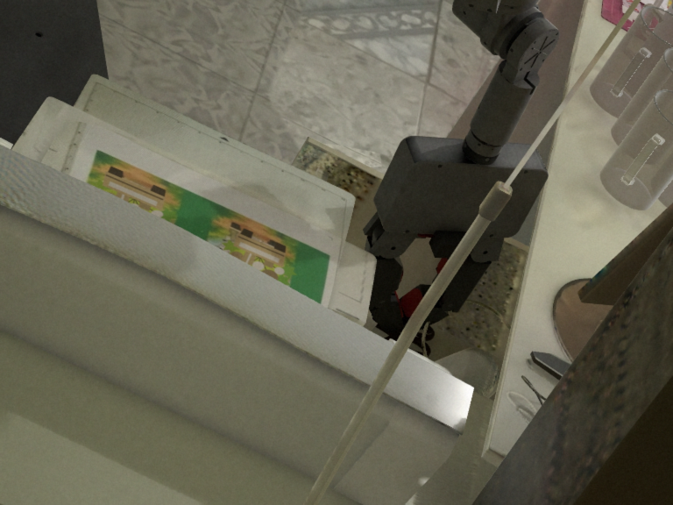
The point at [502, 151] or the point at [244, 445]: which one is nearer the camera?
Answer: The point at [244, 445].
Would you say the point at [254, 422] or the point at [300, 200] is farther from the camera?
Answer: The point at [300, 200].
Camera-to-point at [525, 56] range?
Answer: 2.23 meters.
